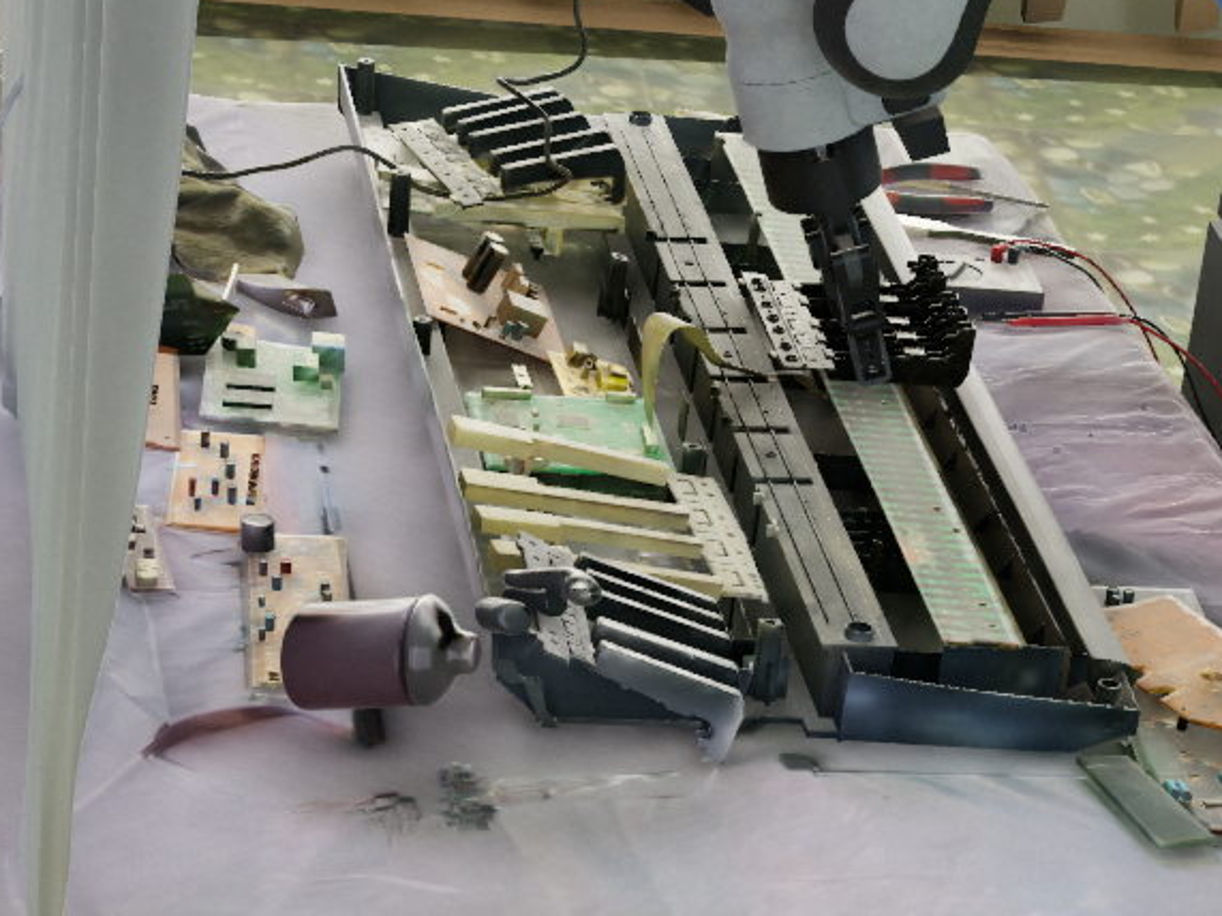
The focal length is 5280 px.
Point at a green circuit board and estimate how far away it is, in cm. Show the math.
Pixel: (311, 377)
Edge pixels: (205, 370), (339, 383)
Span in the image = sqrt((339 - 205)^2 + (383 - 370)^2) = 135 px
Real span: about 8.6 cm
Distance from the camera = focal length * real span / span in the image = 5280 * 8.6 / 135 = 336.4 cm
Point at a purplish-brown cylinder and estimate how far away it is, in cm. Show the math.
Pixel: (373, 660)
Edge pixels: (280, 659), (481, 647)
Span in the image = sqrt((481 - 280)^2 + (659 - 647)^2) = 201 px
Real span: about 11.1 cm
Distance from the camera = focal length * real span / span in the image = 5280 * 11.1 / 201 = 291.6 cm
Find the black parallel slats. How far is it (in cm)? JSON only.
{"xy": [655, 660], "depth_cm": 293.3}
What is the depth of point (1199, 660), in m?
3.110
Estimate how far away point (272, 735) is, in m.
2.929
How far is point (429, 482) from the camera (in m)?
3.274
